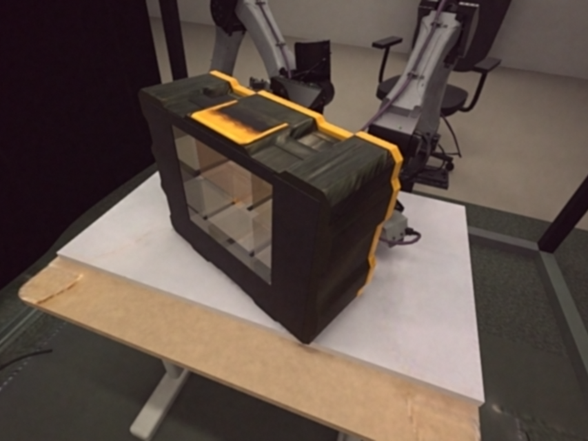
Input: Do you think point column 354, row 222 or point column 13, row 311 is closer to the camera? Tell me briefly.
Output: point column 354, row 222
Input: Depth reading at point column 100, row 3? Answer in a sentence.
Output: It's 1.34 m away.
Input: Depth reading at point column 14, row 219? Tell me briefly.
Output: 1.21 m or so.
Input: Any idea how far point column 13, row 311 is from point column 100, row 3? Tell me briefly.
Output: Looks like 1.26 m.
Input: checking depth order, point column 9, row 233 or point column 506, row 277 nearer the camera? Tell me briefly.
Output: Point column 9, row 233, by the look of it.
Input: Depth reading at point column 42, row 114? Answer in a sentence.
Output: That's 1.25 m.
